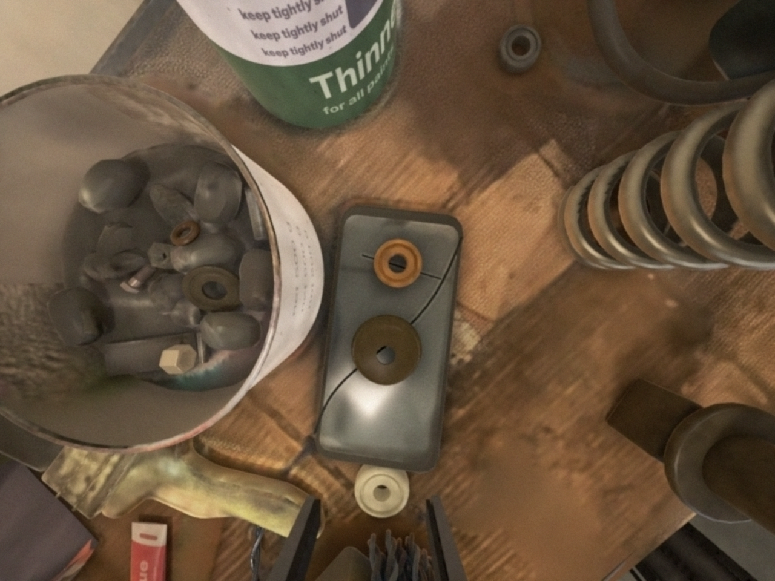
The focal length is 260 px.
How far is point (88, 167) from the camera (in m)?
0.140
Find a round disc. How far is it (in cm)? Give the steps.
Position in the image: (410, 346)
Edge pixels: (351, 350), (422, 350)
Size in pixels = 422 - 351 = 71 px
Physical size ≈ 4.2 cm
Distance from the camera = focal length * physical size / size in pixels = 260 * 4.2 / 71 = 15.4 cm
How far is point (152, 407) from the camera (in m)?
0.140
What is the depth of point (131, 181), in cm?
13.0
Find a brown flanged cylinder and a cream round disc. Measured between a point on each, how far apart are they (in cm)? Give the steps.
Brown flanged cylinder: pixel (722, 450), depth ≈ 12.1 cm
Cream round disc: pixel (399, 482), depth ≈ 17.1 cm
Difference in the image plane ≈ 15.5 cm
Depth difference = 17.1 - 12.1 = 5.0 cm
Straight-line distance = sqrt(difference in the image plane^2 + depth difference^2) = sqrt(15.5^2 + 5.0^2) = 16.3 cm
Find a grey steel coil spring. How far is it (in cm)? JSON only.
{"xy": [674, 201], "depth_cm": 9.8}
